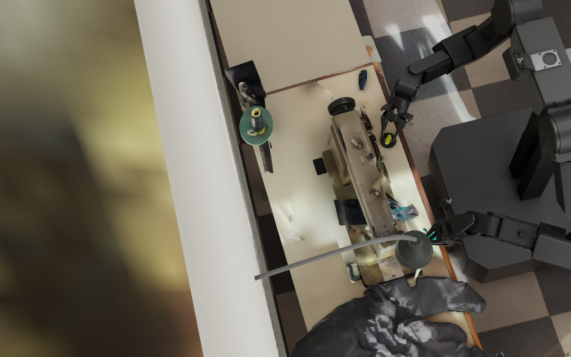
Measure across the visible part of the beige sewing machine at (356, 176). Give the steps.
Real span ~ 17.9 cm
Opposite edges: (332, 185), (384, 168)
Span in pixels = sqrt((384 - 332)**2 + (185 - 168)**2) = 55 px
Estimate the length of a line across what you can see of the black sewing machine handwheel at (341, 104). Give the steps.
Real span ~ 8.8 cm
Opposite edges: (327, 109), (354, 100)
Span in pixels = sqrt((354 - 327)**2 + (109 - 100)**2) = 28 px
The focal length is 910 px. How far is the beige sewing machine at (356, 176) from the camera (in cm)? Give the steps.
Depth = focal length * real span / span in pixels = 910 * 17.9 / 55 = 296.2 cm
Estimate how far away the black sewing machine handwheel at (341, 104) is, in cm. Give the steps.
Depth = focal length * real span / span in pixels = 910 * 8.8 / 28 = 286.0 cm
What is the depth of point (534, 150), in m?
3.276
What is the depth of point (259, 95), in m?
3.045
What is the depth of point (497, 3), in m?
2.687
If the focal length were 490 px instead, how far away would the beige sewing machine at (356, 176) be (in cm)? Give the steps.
Depth = focal length * real span / span in pixels = 490 * 17.9 / 55 = 159.5 cm
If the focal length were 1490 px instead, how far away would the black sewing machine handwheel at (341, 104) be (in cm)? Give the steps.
Depth = focal length * real span / span in pixels = 1490 * 8.8 / 28 = 468.3 cm
